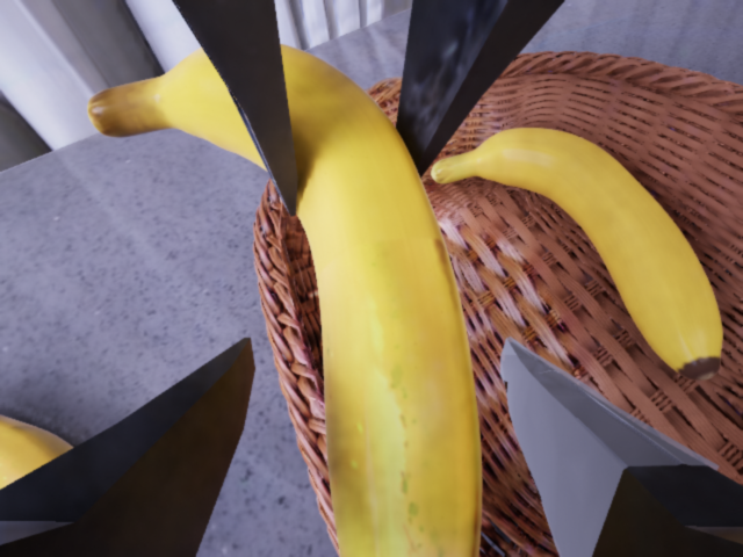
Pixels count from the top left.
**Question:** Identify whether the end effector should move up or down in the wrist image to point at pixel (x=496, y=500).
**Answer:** down

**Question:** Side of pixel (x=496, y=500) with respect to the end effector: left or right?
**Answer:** right

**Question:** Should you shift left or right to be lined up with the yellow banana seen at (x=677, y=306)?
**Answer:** right

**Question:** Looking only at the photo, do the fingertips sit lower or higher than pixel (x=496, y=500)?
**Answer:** higher

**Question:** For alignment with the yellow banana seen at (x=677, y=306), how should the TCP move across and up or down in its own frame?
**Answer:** right 137mm / down 28mm

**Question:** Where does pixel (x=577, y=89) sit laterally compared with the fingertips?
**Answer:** right 141mm

